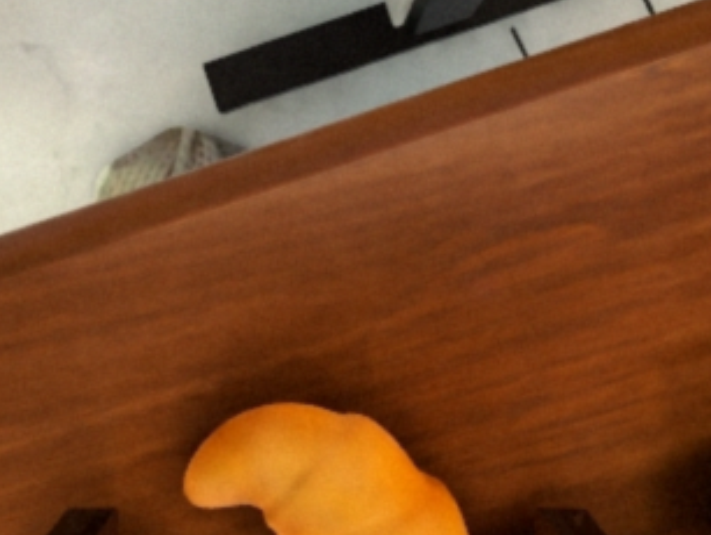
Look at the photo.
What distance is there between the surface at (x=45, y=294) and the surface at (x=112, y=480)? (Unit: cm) About 3.2 cm.
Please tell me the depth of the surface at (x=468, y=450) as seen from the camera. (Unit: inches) About 4.4 in.
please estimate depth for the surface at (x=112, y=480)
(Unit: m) About 0.110 m.
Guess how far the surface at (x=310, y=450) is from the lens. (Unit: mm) About 96 mm.
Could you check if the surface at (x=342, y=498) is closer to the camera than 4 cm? No.
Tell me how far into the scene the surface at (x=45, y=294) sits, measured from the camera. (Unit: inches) About 4.2 in.
